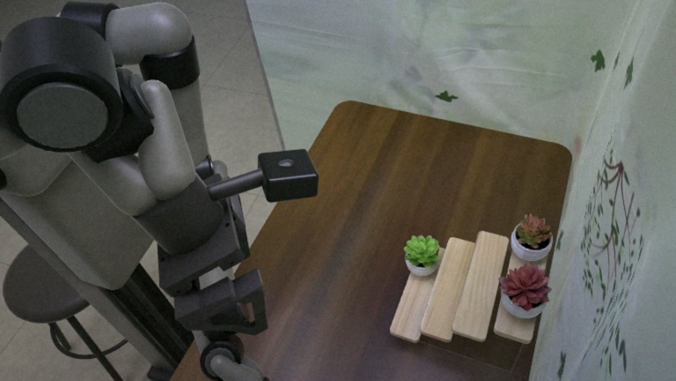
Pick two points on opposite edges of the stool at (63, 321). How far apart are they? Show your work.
Real size ≈ 49.3 cm
Opposite edges: (8, 267), (121, 377)
Size in pixels = √((121 − 8)² + (377 − 267)²) = 158 px
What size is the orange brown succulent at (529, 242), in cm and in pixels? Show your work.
Real size ≈ 6.8 cm
Opposite edges: (520, 257), (544, 220)
Size in pixels = √((544 − 520)² + (257 − 220)²) = 44 px
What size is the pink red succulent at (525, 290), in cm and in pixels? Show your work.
Real size ≈ 6.9 cm
Opposite edges: (517, 269), (535, 316)
Size in pixels = √((535 − 517)² + (316 − 269)²) = 50 px
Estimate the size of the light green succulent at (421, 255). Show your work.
Real size ≈ 7.4 cm
Opposite edges: (421, 235), (421, 276)
Size in pixels = 276 − 235 = 41 px
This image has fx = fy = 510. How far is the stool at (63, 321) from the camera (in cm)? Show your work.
Depth = focal length × real size / size in pixels = 510 × 49.3 / 158 = 159.1 cm
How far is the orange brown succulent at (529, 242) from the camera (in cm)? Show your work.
Depth = focal length × real size / size in pixels = 510 × 6.8 / 44 = 78.8 cm
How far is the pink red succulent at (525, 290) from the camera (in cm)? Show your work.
Depth = focal length × real size / size in pixels = 510 × 6.9 / 50 = 70.4 cm
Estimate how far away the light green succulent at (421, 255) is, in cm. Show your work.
Depth = focal length × real size / size in pixels = 510 × 7.4 / 41 = 92.0 cm
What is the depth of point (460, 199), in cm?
114.1
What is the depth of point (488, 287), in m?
0.843
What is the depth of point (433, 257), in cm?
93.8
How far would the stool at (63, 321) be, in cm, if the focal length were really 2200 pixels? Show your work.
Depth = focal length × real size / size in pixels = 2200 × 49.3 / 158 = 686.5 cm
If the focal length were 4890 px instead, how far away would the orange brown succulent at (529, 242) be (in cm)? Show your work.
Depth = focal length × real size / size in pixels = 4890 × 6.8 / 44 = 755.7 cm
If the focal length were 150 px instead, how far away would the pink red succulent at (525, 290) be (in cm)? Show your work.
Depth = focal length × real size / size in pixels = 150 × 6.9 / 50 = 20.7 cm
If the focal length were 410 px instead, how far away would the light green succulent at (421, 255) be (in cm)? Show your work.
Depth = focal length × real size / size in pixels = 410 × 7.4 / 41 = 74.0 cm
